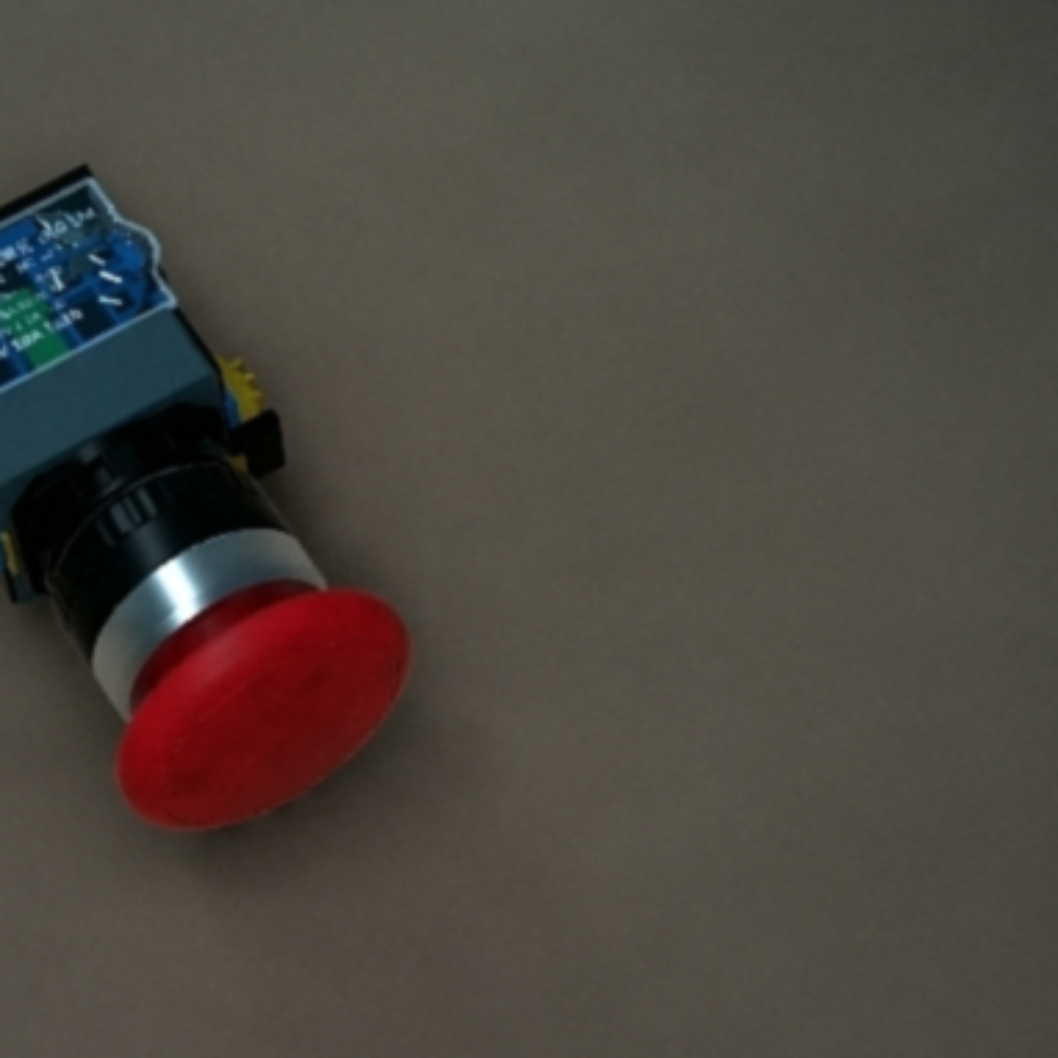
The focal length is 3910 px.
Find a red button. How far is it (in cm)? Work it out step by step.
Location: (87, 472)
Opposite edges: (3, 587), (269, 407)
Size in the image = √((269 - 3)² + (587 - 407)²) = 321 px
True size ≈ 4.0 cm
Distance from the camera = focal length · true size / size in the image = 3910 · 4.0 / 321 = 48.7 cm
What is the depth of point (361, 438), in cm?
50.4
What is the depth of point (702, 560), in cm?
49.3
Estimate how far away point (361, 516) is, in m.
0.499
